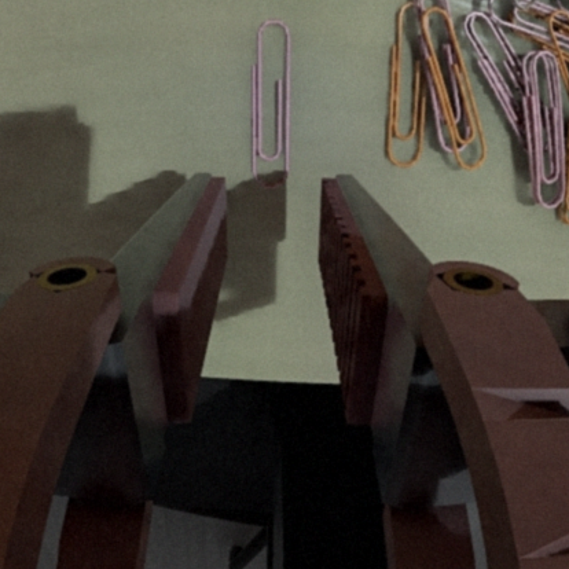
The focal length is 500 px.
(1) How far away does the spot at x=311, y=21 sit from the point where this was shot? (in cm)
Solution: Around 12.1 cm.
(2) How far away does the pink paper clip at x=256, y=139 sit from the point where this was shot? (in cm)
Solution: Around 13.4 cm.
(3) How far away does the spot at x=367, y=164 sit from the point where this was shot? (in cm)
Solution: Around 13.9 cm.
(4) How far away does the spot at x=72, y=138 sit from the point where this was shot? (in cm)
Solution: Around 13.3 cm.
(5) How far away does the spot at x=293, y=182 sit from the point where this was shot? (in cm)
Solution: Around 14.1 cm.
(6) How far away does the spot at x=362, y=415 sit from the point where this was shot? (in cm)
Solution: Around 6.3 cm.
